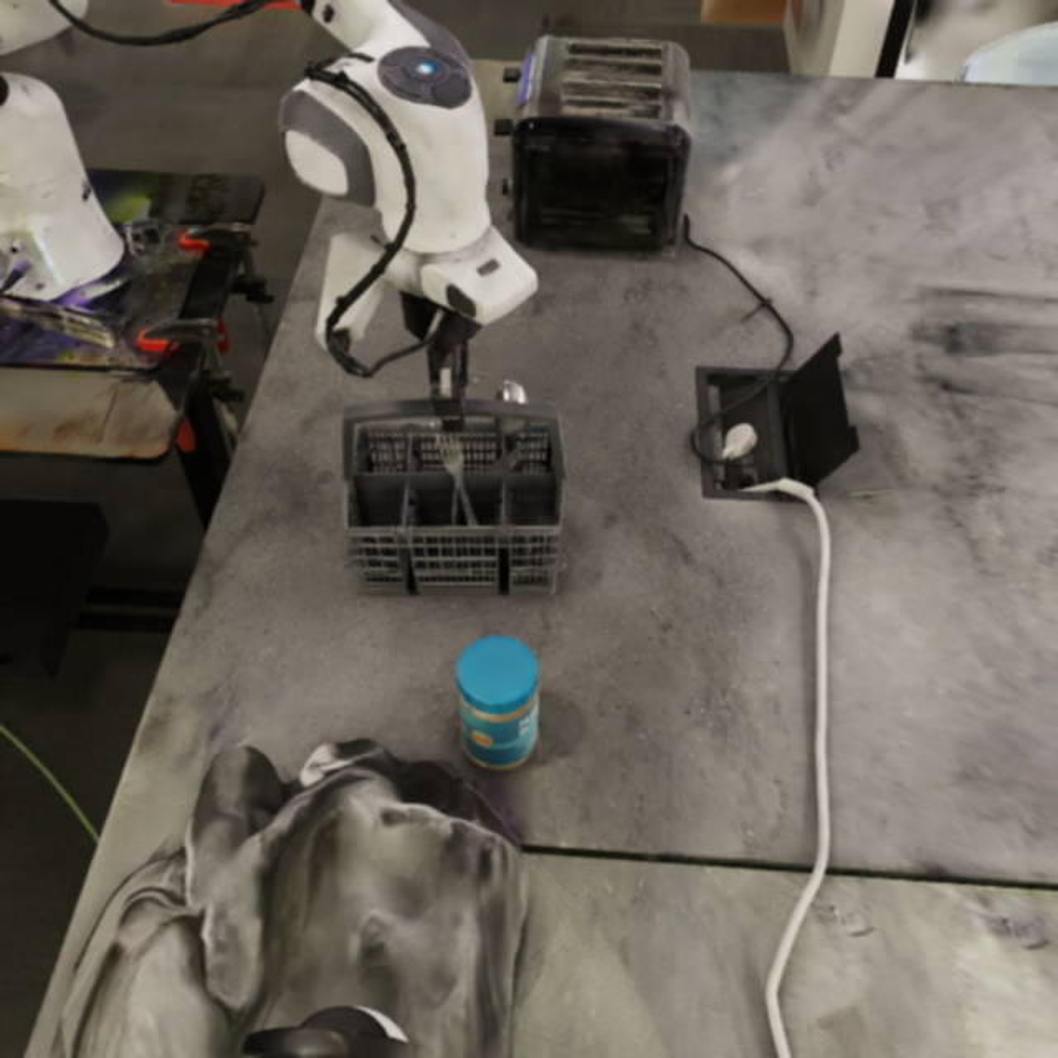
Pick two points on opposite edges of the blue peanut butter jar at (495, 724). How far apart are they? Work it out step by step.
Physical size ≈ 7.0 cm
Endpoints: (461, 727), (537, 722)
Size in pixels = √((537 - 461)² + (727 - 722)²) = 76 px
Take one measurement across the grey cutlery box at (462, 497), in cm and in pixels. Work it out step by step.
Physical size ≈ 22.9 cm
Endpoints: (342, 497), (564, 497)
Size in pixels = 564 - 342 = 222 px
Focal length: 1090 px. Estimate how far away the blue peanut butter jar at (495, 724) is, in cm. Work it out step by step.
Distance = focal length × physical size / size in pixels = 1090 × 7.0 / 76 = 100.4 cm
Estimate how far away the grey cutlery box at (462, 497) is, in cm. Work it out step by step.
Distance = focal length × physical size / size in pixels = 1090 × 22.9 / 222 = 112.4 cm
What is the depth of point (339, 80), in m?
0.786
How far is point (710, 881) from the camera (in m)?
0.974
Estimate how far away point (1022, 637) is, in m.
1.140
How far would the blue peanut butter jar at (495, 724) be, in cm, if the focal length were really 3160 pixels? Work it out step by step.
Distance = focal length × physical size / size in pixels = 3160 × 7.0 / 76 = 291.1 cm
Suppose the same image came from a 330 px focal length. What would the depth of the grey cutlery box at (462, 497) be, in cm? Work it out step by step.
Distance = focal length × physical size / size in pixels = 330 × 22.9 / 222 = 34.0 cm
